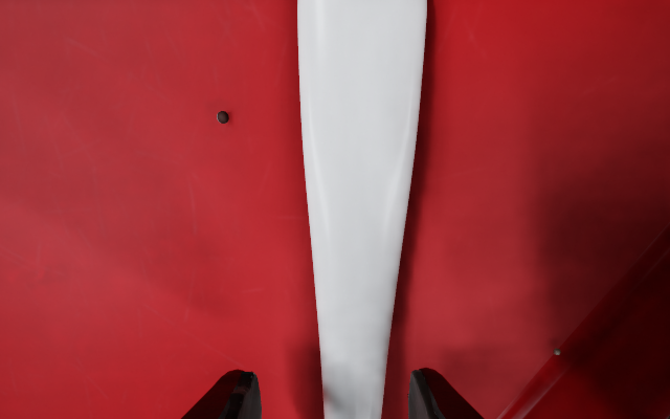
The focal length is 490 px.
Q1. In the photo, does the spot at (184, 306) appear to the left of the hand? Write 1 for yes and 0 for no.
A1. 1

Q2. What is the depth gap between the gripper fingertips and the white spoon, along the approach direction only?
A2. Approx. 0.8 centimetres

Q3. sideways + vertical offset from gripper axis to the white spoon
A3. Right 0.5 centimetres, then up 6.2 centimetres

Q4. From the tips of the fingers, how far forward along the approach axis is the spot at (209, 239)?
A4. Approx. 1.5 centimetres

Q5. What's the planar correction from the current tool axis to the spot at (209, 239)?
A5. Left 2.4 centimetres, then up 2.6 centimetres

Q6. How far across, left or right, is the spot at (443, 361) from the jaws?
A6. Right 2.5 centimetres

